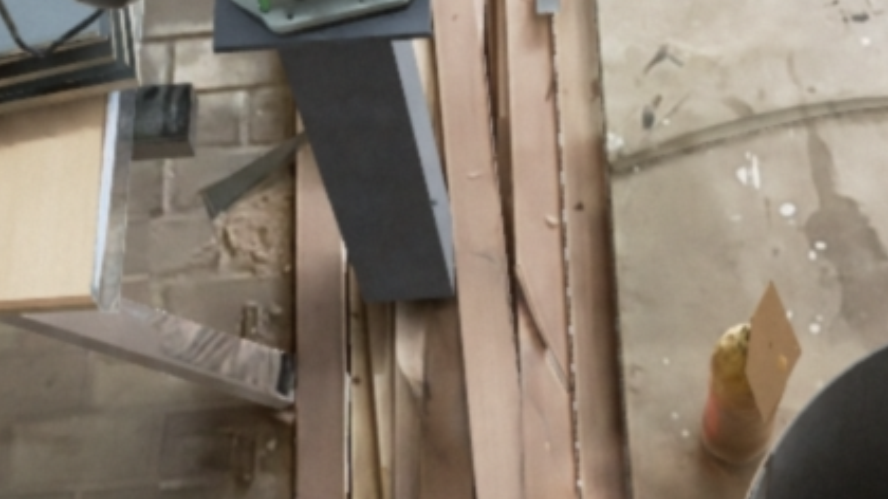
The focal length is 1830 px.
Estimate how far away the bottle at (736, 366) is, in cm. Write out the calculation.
True size: about 9.6 cm
Endpoints: (710, 357), (786, 384)
Size in the image = sqrt((786 - 710)^2 + (384 - 357)^2) = 81 px
Distance = focal length * true size / size in the image = 1830 * 9.6 / 81 = 216.9 cm
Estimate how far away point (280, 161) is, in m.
2.785
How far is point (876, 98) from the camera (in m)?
2.687
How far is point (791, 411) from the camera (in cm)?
246.3
